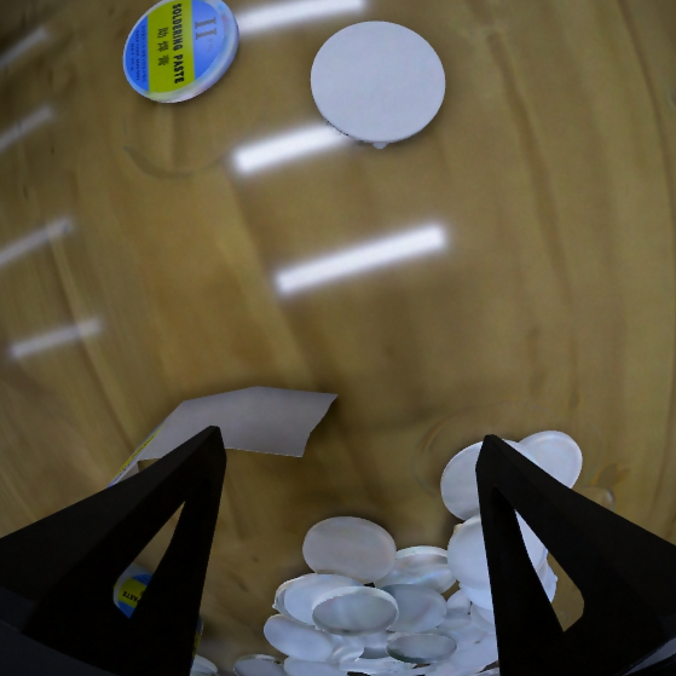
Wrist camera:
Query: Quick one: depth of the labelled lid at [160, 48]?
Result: approx. 13.0 cm
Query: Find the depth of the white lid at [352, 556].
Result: approx. 20.8 cm
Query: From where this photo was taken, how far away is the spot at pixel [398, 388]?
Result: approx. 18.4 cm
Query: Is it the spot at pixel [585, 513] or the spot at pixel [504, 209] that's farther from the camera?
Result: the spot at pixel [504, 209]
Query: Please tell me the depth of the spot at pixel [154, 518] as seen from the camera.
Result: approx. 6.7 cm
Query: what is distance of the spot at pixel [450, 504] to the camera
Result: approx. 19.8 cm
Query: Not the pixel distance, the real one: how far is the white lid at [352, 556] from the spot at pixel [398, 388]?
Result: approx. 10.8 cm
